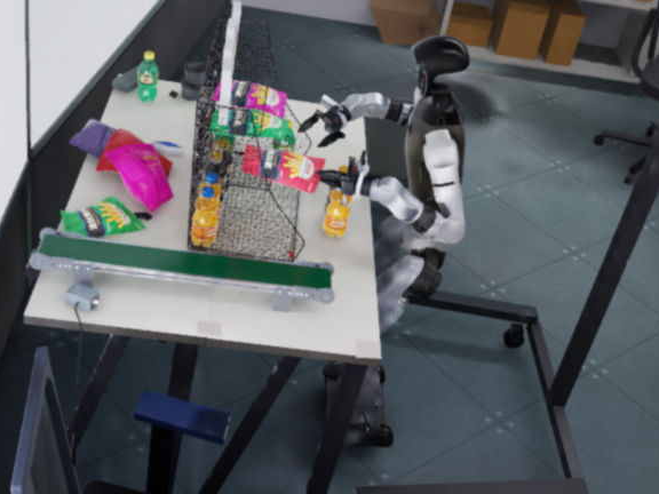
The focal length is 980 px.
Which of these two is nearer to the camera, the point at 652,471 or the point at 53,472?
the point at 53,472

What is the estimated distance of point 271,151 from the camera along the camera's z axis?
2.373 metres

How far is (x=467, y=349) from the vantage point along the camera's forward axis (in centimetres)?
350.3

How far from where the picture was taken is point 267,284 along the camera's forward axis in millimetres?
2261

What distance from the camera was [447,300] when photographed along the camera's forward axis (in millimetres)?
3436

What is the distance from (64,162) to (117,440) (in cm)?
110.2

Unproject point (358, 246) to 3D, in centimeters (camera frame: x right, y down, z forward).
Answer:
(7.7, -0.2, 256.4)

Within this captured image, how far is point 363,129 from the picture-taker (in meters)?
3.078

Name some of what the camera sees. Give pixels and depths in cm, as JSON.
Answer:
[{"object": "green chip bag", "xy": [93, 223], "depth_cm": 241.0}, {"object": "red chip bag", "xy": [280, 173], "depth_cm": 231.8}, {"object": "pink chip bag", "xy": [145, 177], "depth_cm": 252.5}, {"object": "green conveyor", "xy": [244, 271], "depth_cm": 228.2}, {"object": "purple chip bag", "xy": [94, 134], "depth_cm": 266.3}, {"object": "black wire rack", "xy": [192, 190], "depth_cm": 233.2}]

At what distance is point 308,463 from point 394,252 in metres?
0.701

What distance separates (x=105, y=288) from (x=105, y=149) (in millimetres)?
530

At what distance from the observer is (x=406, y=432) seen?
3.121 m

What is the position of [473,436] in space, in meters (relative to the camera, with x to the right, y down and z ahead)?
(0.466, 0.614, 3.158)

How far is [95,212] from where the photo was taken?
243.9 cm

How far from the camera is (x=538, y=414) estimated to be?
3.291 metres

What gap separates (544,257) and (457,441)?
120.2cm

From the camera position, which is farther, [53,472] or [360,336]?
[360,336]

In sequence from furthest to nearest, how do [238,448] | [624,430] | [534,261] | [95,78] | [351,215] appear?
1. [534,261]
2. [95,78]
3. [624,430]
4. [351,215]
5. [238,448]
